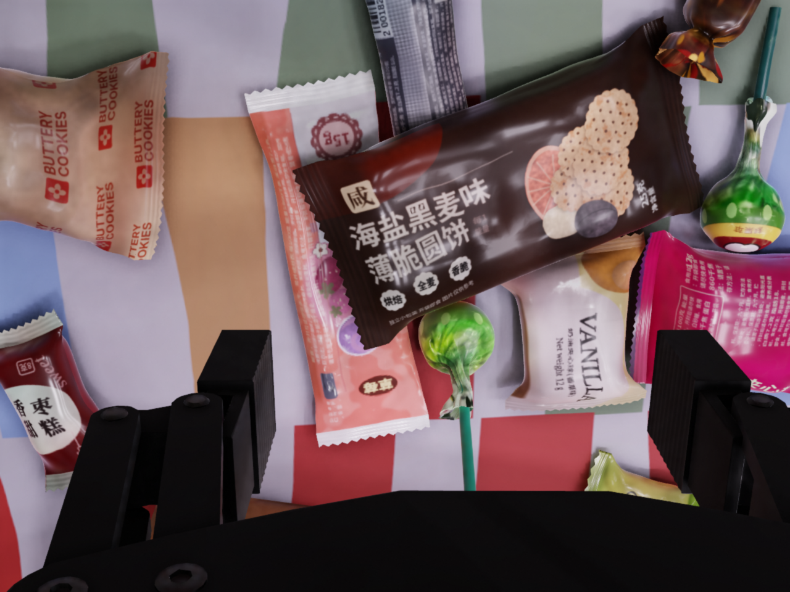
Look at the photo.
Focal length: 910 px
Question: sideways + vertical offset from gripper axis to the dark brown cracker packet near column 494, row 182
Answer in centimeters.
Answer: 1.9 cm right / 0.3 cm up

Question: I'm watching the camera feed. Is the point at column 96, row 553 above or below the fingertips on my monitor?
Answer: Below

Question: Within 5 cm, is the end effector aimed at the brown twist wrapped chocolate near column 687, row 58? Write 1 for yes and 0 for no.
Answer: 0

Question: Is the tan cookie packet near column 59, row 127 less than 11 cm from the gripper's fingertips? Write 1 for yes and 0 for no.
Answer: 0

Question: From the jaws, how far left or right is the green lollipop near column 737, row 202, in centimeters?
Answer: 9.8 cm right

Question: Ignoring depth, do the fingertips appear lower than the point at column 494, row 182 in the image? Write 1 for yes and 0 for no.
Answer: 1

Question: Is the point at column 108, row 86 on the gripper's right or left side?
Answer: Left

